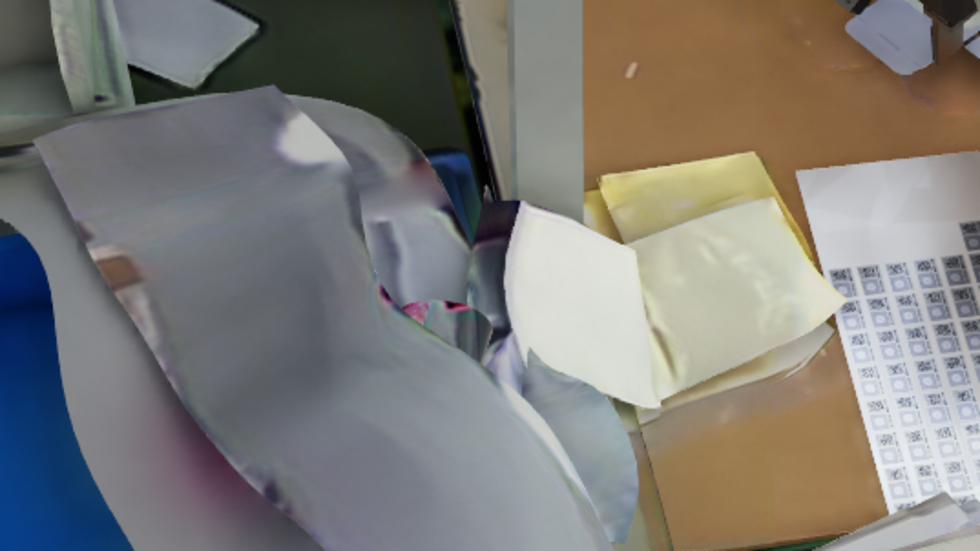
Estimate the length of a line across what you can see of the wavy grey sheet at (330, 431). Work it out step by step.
Physical size ≈ 14.0 cm
Edges: (253, 488), (450, 344)
Apparent size = √((450 − 253)² + (488 − 344)²) = 244 px
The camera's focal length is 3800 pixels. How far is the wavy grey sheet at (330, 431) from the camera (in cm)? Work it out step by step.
Depth = focal length × physical size ÷ apparent size = 3800 × 14.0 ÷ 244 = 218.0 cm
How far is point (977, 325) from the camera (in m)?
2.381
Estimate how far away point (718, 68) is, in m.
2.543
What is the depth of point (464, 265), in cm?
232.2
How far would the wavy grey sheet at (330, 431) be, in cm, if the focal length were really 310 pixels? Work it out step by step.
Depth = focal length × physical size ÷ apparent size = 310 × 14.0 ÷ 244 = 17.8 cm
